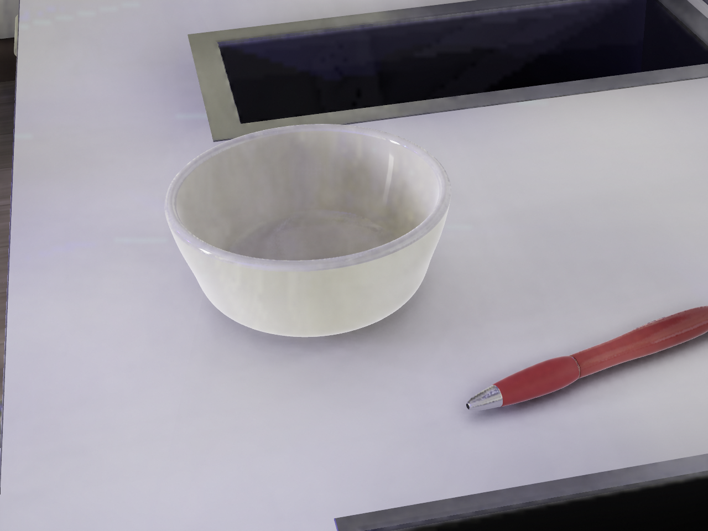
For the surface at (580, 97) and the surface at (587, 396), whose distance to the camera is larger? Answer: surface at (580, 97)
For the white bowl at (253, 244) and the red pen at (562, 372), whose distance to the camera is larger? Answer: white bowl
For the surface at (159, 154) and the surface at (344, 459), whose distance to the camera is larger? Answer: surface at (159, 154)
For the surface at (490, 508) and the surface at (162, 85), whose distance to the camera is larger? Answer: surface at (162, 85)
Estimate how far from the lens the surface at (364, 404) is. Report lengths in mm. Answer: 561
